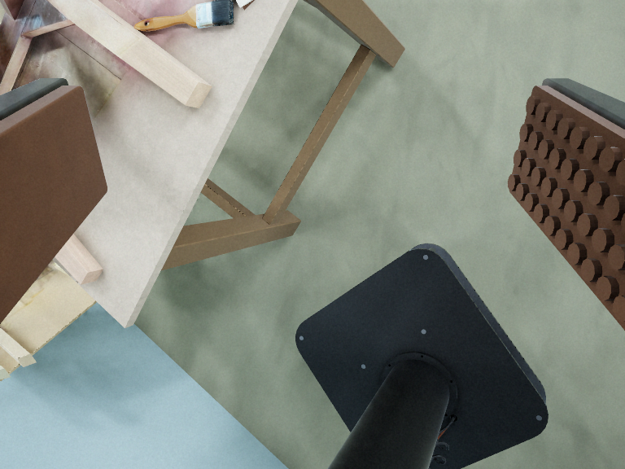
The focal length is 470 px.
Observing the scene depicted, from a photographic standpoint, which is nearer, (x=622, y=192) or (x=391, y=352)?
(x=622, y=192)

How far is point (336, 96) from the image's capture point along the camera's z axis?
1.364 metres

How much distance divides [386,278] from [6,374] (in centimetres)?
105.1

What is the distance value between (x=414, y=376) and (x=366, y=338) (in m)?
0.192

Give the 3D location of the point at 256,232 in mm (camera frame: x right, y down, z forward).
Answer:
(-168, -6, 1421)

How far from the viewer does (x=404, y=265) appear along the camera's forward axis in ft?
3.886

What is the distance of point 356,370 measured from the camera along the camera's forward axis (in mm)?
1269

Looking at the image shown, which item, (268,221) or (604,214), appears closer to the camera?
(604,214)

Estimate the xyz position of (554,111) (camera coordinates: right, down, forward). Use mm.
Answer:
(37, -19, 72)

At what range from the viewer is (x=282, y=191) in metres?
1.467

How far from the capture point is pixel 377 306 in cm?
122.5

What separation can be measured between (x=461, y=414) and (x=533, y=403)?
0.557 feet

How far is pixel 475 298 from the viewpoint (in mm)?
1218

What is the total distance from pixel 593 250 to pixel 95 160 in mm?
82

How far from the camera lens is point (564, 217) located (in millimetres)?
72

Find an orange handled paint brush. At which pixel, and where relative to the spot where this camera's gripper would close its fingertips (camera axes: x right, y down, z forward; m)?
[202,17], offset (-0.180, -0.333, 0.677)

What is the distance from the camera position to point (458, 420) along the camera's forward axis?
1.174m

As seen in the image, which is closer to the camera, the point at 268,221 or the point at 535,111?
the point at 535,111
